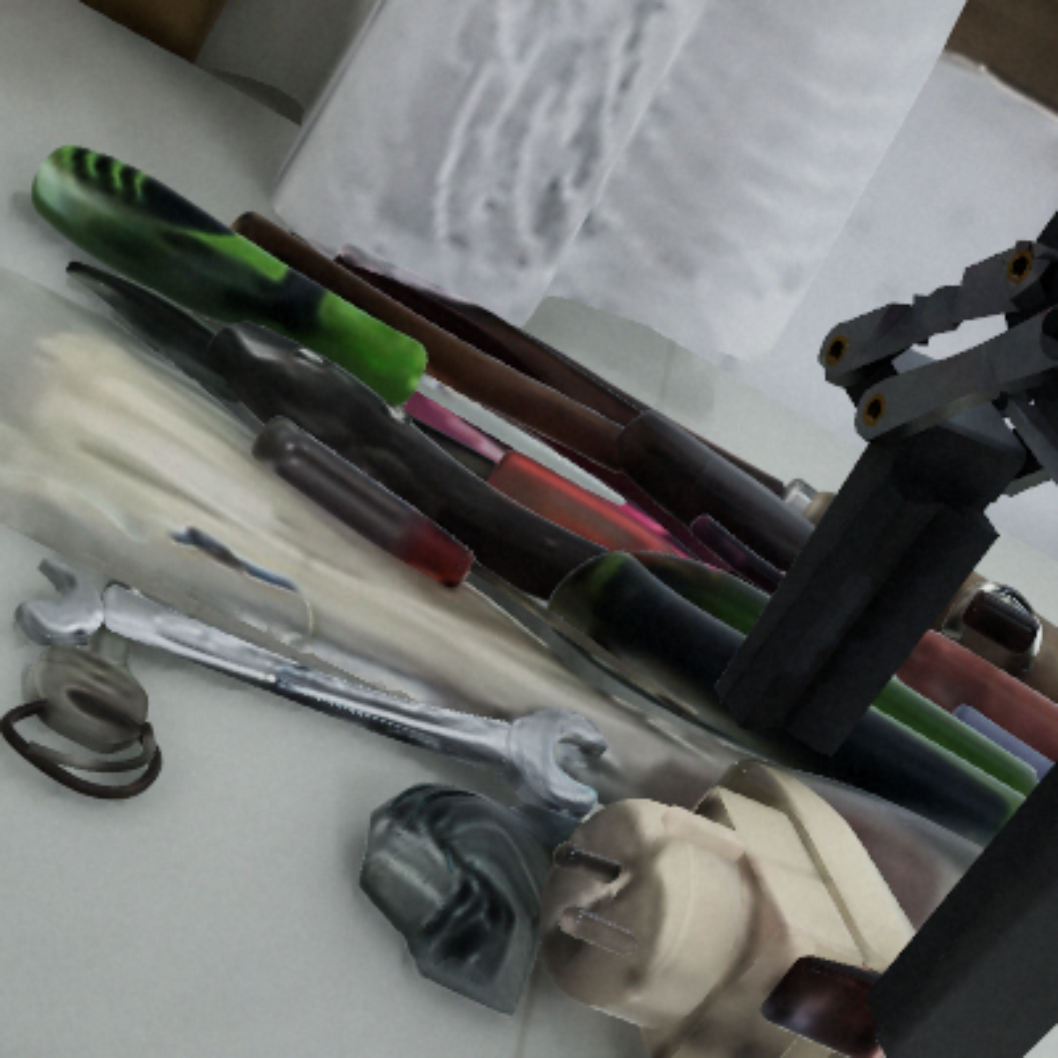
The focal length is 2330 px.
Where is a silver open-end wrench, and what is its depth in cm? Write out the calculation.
Position in the image: (67, 614)
Endpoints: (57, 597), (557, 759)
Span in pixels = sqrt((557 - 57)^2 + (759 - 597)^2) = 526 px
Actual span: about 9.9 cm
Depth = focal length * actual span / span in pixels = 2330 * 9.9 / 526 = 43.9 cm
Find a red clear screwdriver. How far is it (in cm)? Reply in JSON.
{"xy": [448, 554], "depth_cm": 47.0}
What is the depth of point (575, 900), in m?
0.391
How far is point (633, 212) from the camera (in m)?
0.623
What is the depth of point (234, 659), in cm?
42.1
